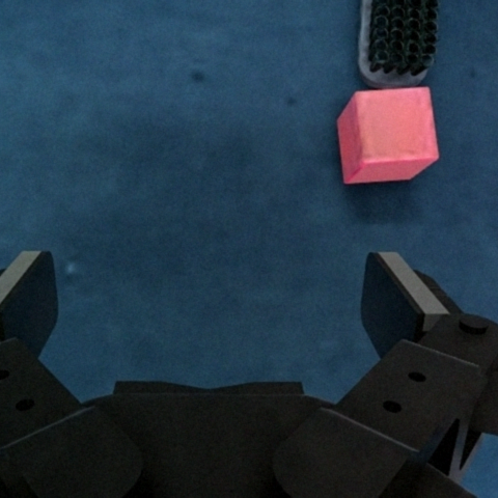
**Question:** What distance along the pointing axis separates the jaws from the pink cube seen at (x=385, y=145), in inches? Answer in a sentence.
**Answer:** The pink cube seen at (x=385, y=145) lies ahead of the gripper tips, along the gripper axis, by 4.3 inches.

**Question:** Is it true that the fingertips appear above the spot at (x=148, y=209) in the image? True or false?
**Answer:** False.

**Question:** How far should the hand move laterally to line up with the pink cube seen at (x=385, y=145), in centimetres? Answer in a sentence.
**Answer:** Seen from the wrist camera, the pink cube seen at (x=385, y=145) is offset from the fingertips by 8.2 centimetres right.

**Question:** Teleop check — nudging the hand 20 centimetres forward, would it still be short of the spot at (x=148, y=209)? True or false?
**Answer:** false

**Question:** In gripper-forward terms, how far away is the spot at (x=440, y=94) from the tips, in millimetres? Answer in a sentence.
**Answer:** For the fingertips to be even with the spot at (x=440, y=94), the arm must advance 163 millimetres.

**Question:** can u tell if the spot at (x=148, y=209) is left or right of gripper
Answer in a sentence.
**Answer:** Measured against the claw, the spot at (x=148, y=209) lies left.

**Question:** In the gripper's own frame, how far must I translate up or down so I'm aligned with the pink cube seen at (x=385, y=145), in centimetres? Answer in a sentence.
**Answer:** The up/down move of the end effector in its own frame that lines it up with the pink cube seen at (x=385, y=145) is 1.6 centimetres up.

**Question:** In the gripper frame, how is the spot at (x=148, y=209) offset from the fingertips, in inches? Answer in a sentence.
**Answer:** Measured from the fingertips in gripper coordinates, the spot at (x=148, y=209) lies 1.3 inches left, 0.8 inches down and 5.1 inches forward.

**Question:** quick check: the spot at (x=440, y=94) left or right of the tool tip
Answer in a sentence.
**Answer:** Relative to the gripper, the spot at (x=440, y=94) is on the right.

